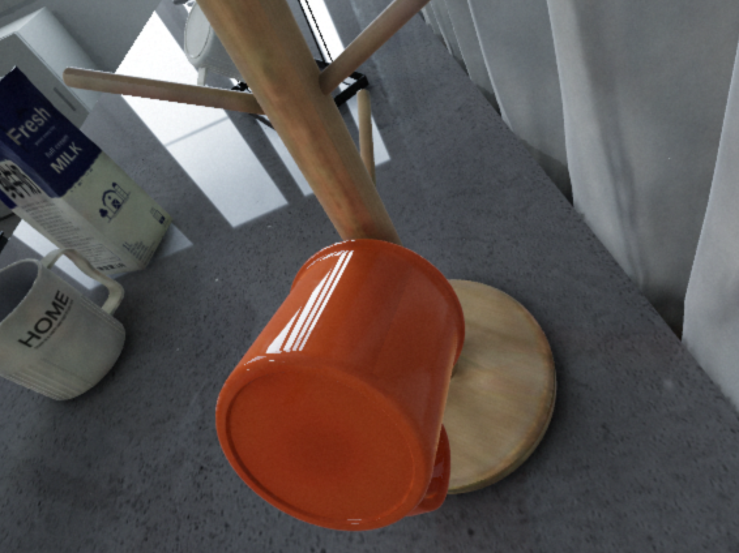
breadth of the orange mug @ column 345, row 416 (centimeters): 6.3
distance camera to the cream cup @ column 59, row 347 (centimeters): 34.1
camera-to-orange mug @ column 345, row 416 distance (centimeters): 11.7
